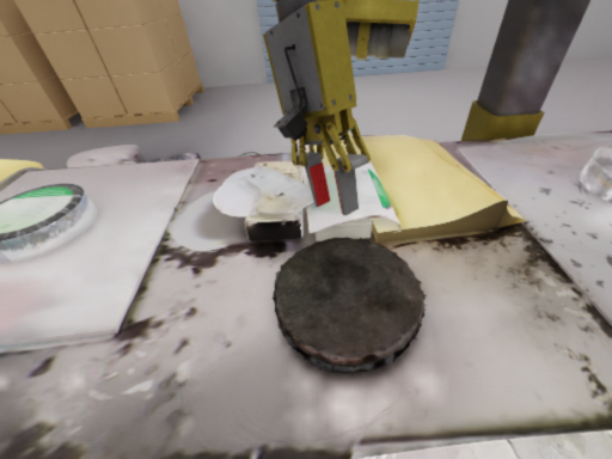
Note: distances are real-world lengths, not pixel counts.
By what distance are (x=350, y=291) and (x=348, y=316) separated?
1.54 inches

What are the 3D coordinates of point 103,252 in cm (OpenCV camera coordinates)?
(-37.0, 4.3, 51.9)

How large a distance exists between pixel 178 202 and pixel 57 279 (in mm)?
252

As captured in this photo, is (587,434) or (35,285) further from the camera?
(35,285)

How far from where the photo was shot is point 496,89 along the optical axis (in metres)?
0.772

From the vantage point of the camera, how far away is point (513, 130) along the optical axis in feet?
2.634

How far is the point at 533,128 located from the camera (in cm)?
79.9

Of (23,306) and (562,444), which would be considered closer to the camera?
(562,444)

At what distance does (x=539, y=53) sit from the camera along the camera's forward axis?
68.6 cm

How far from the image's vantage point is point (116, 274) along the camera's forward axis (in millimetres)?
477

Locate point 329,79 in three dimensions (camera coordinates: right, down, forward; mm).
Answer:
(23, -145, 275)

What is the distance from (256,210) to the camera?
0.509 metres

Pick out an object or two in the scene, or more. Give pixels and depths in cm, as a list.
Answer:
- dark round disc (359, 314): 36.2 cm

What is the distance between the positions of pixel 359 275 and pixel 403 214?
0.587ft

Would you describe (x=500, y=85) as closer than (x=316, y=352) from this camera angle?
No

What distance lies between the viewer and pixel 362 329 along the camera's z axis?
0.346 meters

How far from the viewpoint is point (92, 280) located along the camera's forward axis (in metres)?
0.470

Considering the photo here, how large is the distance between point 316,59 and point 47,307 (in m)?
0.519
